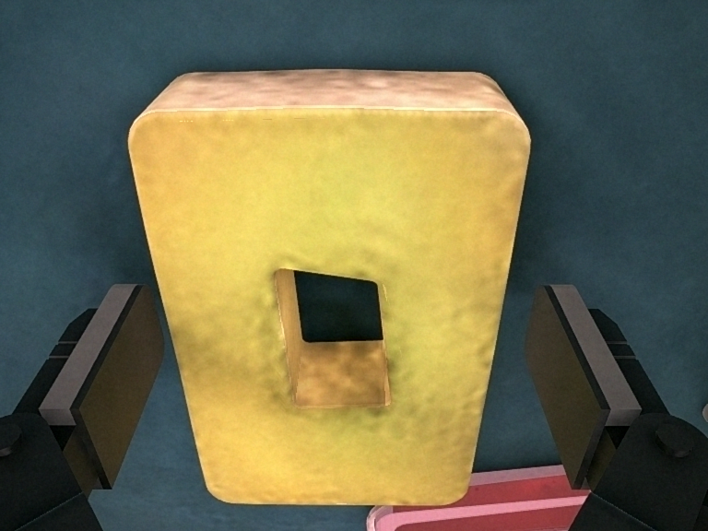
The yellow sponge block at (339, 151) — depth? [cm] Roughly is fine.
Around 10cm
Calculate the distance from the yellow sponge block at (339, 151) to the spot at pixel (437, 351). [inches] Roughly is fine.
Around 2in
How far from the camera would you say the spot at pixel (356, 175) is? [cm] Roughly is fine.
Around 10cm
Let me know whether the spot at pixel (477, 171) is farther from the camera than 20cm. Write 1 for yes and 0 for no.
0
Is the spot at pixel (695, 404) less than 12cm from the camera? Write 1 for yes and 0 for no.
0
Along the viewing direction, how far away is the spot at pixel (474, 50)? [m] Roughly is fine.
Around 0.11m
